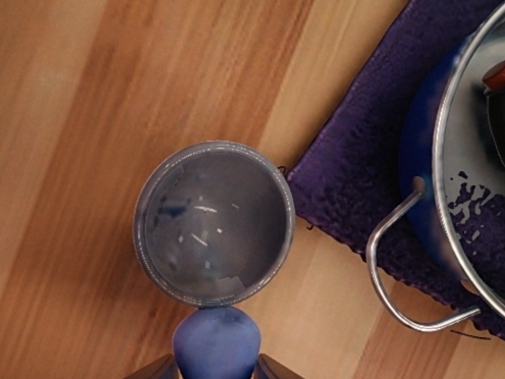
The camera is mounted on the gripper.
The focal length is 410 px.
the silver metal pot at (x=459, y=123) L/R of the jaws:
right
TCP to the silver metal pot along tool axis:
0.050 m
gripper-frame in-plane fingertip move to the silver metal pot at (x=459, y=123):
0.074 m right, then 0.046 m up
